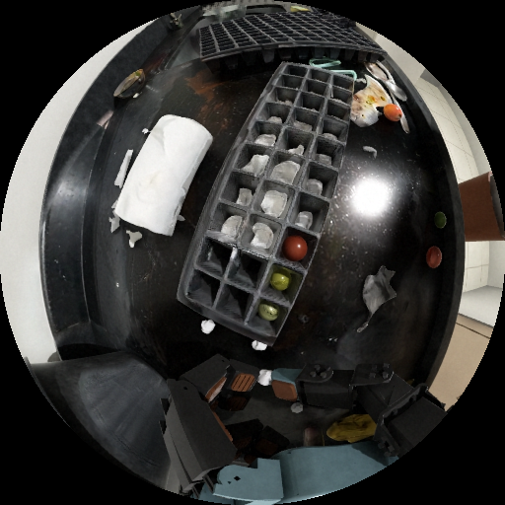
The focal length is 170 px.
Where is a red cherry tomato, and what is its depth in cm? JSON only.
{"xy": [288, 249], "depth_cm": 12.2}
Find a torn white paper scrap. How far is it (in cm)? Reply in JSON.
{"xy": [126, 163], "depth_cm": 18.4}
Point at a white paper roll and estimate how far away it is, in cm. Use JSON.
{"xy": [146, 184], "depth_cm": 11.5}
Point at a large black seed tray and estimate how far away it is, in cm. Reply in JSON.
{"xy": [267, 56], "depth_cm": 13.4}
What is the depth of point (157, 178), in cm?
11.7
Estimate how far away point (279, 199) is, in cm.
12.7
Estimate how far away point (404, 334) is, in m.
0.14
